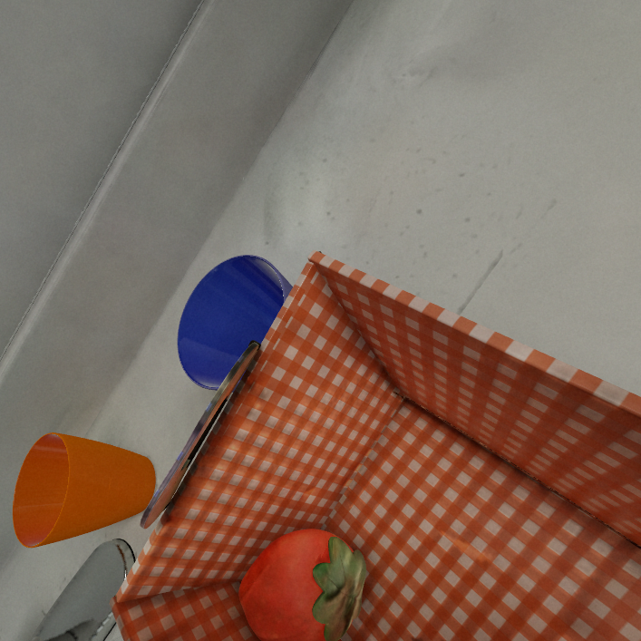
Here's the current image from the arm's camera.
**Give the depth of the orange cup at (58,486) relative to the camera. Report lengths in cm. A rough figure will do.**
26 cm

**Between point (570,283) and the red-orange toy fruit at (305,576), which is further from where the shot was taken?**
Point (570,283)

**Camera distance of point (208,593)? Report lengths in cm. A rough figure will do.**
16 cm

**what depth is point (237,188) at
Report lengths in cm. A rough figure will do.**
36 cm

